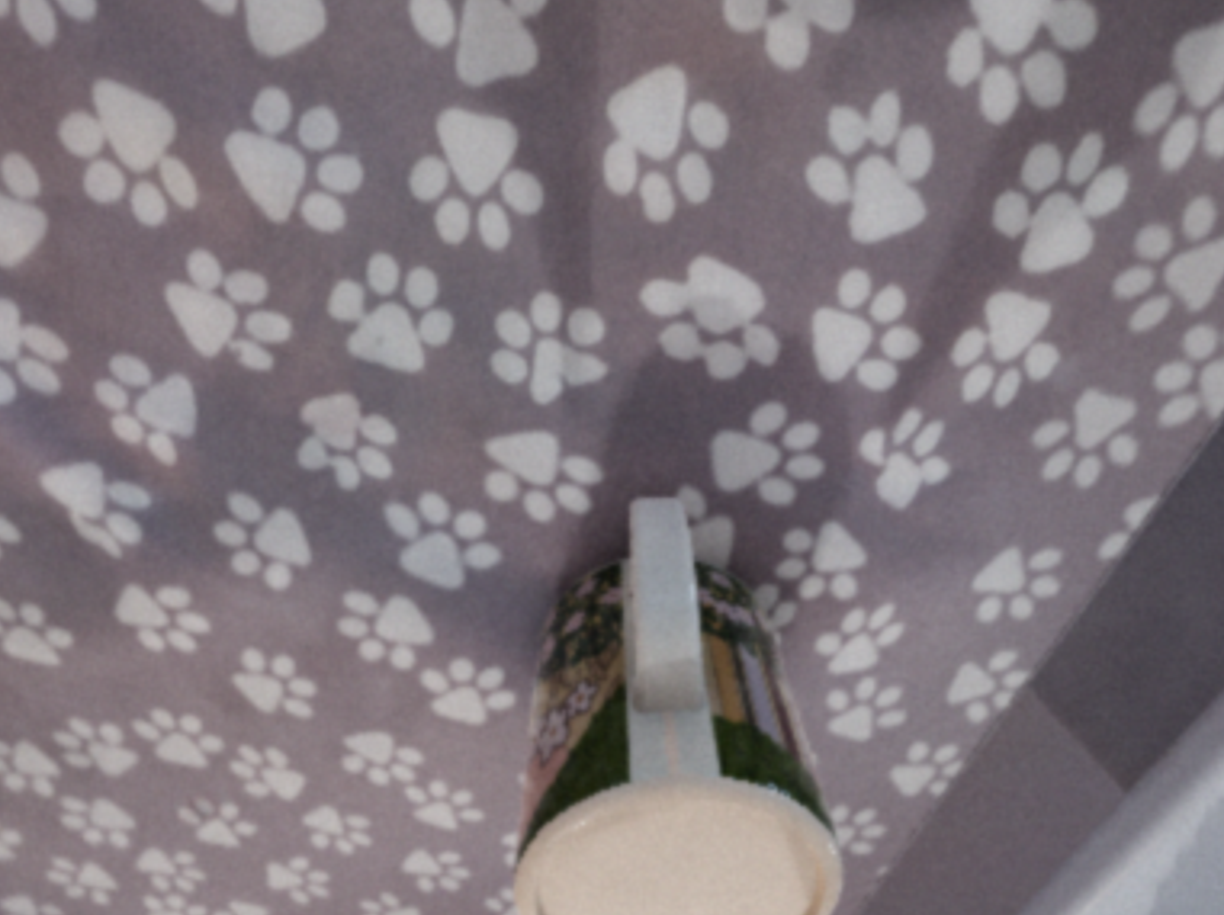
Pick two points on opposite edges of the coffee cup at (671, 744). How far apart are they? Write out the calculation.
True size ≈ 6.7 cm
Opposite edges: (526, 744), (808, 744)
Size in pixels = 808 − 526 = 282 px
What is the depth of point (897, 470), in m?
0.165
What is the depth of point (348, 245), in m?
0.145
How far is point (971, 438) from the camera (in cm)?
16.3
